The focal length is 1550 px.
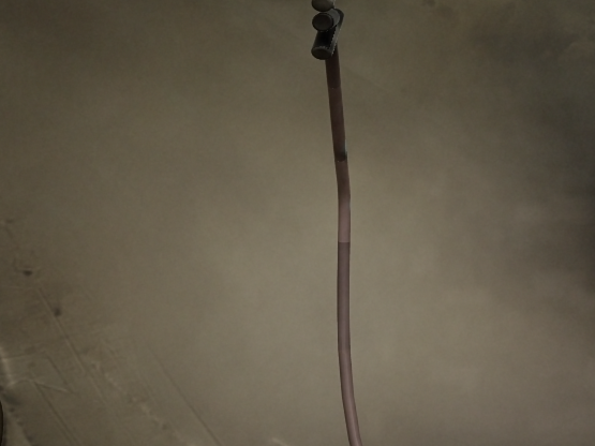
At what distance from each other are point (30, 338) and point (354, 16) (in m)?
0.56

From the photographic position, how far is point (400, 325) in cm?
150.0

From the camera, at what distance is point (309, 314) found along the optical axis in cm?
151.4

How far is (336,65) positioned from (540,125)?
4.004ft

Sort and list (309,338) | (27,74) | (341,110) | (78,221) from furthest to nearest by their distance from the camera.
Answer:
(27,74) > (78,221) > (309,338) > (341,110)

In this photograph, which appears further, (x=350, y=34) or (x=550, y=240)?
(x=350, y=34)

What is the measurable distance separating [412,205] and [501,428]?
284 millimetres

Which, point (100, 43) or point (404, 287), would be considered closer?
point (404, 287)

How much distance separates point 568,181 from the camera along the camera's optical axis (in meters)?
1.61

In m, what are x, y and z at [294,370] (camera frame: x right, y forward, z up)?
(-0.003, 1.471, -0.140)

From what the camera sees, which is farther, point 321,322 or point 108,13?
point 108,13

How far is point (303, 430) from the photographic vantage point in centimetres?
142.6

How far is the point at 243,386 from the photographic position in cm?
146.2

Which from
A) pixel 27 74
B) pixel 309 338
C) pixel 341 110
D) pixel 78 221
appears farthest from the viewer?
pixel 27 74

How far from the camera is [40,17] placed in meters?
1.82

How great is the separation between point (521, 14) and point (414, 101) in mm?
189

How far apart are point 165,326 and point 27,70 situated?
413 millimetres

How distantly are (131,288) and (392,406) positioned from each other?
0.968ft

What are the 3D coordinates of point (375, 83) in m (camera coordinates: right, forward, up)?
(0.087, 1.723, 0.156)

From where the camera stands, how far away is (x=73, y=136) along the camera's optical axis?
169.1 cm

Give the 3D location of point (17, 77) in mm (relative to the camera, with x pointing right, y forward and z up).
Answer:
(-317, 1757, 165)

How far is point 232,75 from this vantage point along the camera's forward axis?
174.3cm

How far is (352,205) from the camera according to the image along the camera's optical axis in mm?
1605
